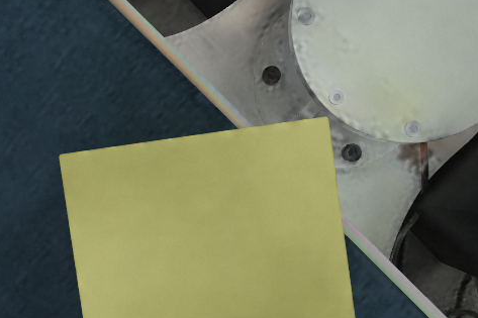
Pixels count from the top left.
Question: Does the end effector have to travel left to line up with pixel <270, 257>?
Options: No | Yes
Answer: No

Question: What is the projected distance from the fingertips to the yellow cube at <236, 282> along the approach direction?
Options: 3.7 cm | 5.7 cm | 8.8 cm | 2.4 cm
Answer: 5.7 cm

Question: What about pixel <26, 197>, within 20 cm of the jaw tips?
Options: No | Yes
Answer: Yes

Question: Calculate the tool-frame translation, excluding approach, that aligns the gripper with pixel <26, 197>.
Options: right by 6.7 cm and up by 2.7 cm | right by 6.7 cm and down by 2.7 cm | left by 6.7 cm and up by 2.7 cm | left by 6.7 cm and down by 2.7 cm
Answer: left by 6.7 cm and down by 2.7 cm

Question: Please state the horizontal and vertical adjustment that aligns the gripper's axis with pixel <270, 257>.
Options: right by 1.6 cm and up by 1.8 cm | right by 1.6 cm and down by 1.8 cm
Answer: right by 1.6 cm and down by 1.8 cm

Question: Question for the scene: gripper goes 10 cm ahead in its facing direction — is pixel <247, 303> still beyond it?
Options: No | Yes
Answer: No

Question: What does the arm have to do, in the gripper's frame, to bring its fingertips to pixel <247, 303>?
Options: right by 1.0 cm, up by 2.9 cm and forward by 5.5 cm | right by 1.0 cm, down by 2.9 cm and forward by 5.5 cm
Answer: right by 1.0 cm, down by 2.9 cm and forward by 5.5 cm

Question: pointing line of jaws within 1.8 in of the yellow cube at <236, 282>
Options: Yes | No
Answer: Yes

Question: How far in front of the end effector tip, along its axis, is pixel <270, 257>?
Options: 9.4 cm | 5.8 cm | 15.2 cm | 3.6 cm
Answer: 5.8 cm

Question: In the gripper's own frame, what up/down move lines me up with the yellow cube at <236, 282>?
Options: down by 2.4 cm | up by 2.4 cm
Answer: down by 2.4 cm

